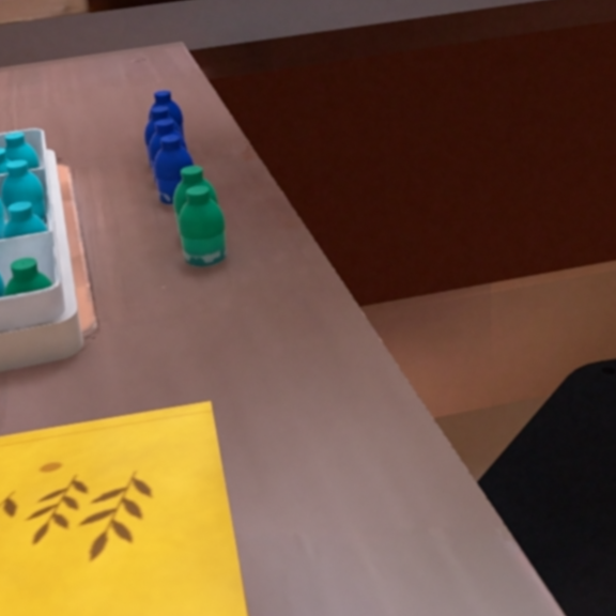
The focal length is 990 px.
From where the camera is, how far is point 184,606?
221 mm

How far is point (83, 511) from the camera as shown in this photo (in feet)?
0.832

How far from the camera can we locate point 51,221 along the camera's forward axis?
0.515 meters

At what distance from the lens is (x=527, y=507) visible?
85.6cm

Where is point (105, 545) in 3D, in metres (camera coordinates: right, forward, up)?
(-0.049, 0.240, -0.056)

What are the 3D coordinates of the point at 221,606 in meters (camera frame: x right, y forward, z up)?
(-0.019, 0.220, -0.063)

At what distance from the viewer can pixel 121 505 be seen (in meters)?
0.256

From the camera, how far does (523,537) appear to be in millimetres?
827

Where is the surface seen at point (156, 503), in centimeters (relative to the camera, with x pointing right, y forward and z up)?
(-3.9, 25.7, -4.9)

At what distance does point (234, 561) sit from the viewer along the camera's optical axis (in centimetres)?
23.4

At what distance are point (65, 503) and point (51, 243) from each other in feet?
0.918

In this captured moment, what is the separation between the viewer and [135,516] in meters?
0.252

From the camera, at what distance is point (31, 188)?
22.73 inches
